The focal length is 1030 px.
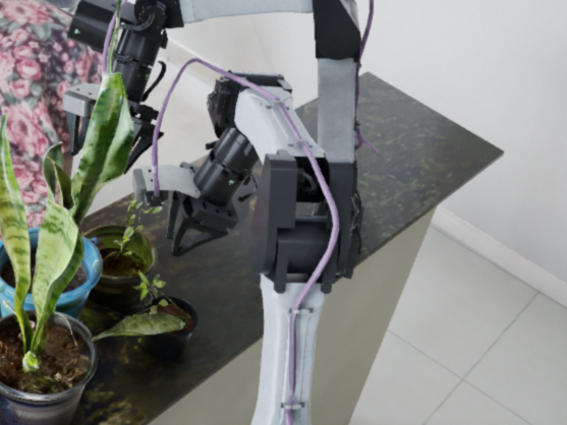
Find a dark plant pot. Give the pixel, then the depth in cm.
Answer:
(48,377), 122.7 cm

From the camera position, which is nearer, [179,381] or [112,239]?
[179,381]

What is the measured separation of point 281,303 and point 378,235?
701 millimetres

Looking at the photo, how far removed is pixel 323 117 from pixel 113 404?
0.51m

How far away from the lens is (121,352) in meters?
1.41

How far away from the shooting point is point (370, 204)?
5.941 feet

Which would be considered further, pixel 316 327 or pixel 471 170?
pixel 471 170

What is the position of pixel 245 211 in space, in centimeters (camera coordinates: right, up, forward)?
(-6.3, 0.1, 171.6)

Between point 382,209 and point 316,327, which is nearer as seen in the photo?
point 316,327

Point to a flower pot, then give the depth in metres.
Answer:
(165,335), 1.379 metres

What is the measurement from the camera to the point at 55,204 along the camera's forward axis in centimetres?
108.9

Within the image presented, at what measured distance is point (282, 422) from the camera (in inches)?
43.04

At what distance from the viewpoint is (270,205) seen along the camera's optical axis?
1.04 meters

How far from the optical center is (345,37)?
141.0 cm

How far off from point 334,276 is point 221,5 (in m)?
0.50

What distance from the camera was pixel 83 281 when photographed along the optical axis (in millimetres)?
1371

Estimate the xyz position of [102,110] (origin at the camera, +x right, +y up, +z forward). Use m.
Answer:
(-0.192, 0.109, 1.095)

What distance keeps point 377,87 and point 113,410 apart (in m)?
1.04

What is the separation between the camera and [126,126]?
3.665ft
